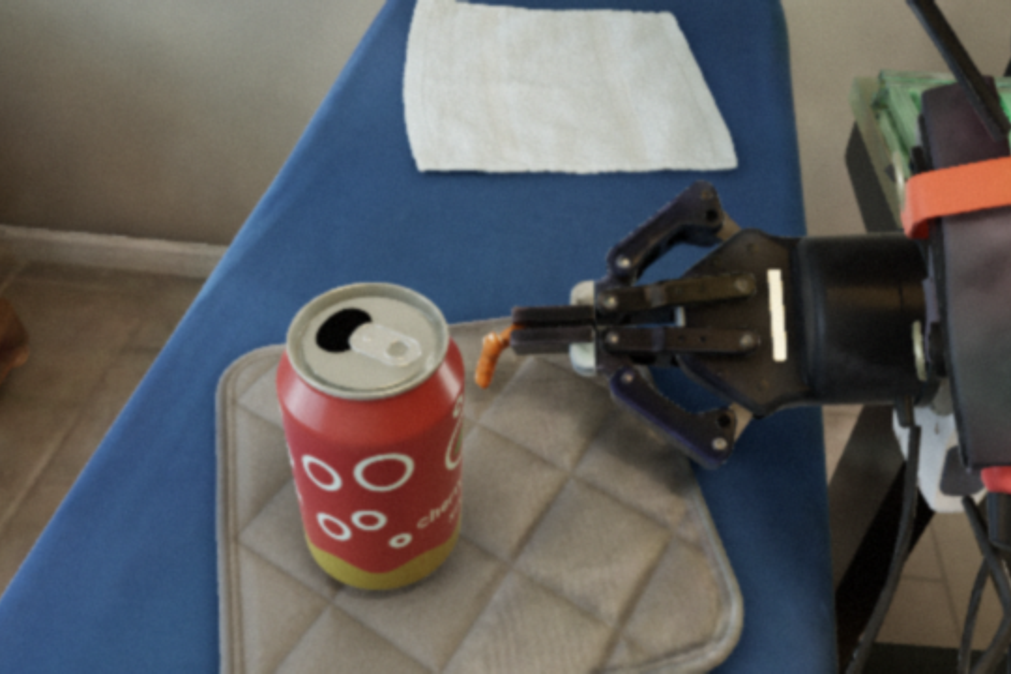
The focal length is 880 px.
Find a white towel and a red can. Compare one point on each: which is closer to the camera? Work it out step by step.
White towel: pixel (652, 113), depth ≈ 64.4 cm
Red can: pixel (375, 437), depth ≈ 28.2 cm
Compare the depths: 28.2 < 64.4
Closer to the camera: red can
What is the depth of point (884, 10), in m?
1.321
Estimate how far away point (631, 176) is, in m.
0.594
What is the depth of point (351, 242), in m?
0.528
